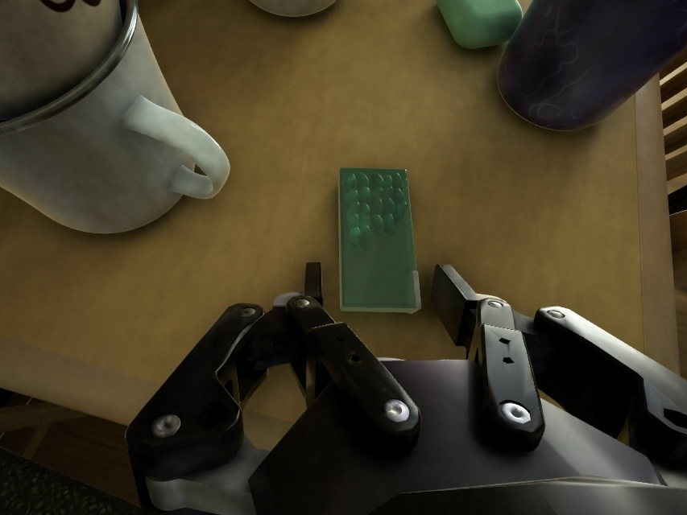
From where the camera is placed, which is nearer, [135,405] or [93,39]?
[93,39]

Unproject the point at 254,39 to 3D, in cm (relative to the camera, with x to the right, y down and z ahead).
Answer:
(-6.0, -14.6, 23.0)

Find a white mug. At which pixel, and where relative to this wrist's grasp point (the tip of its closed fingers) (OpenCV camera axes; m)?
[70, 154], offset (-0.113, -0.047, -0.057)

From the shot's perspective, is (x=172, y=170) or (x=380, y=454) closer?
(x=380, y=454)

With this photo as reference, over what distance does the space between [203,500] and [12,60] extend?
0.127m

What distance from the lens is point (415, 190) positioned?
201mm

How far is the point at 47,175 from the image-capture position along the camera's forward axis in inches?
4.82

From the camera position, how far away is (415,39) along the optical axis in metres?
0.240

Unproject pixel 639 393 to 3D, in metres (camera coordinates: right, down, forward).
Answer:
(0.074, 0.034, 0.092)

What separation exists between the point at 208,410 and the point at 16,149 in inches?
4.24

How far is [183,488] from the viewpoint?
7.1cm

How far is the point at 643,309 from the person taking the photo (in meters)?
0.187

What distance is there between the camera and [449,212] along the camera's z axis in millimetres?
198

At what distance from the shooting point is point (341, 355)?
3.54 inches

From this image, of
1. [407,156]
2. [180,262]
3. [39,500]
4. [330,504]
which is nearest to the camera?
[330,504]

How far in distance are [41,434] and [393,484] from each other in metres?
0.876

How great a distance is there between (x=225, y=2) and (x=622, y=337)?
1.038 ft

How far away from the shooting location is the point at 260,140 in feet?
0.670
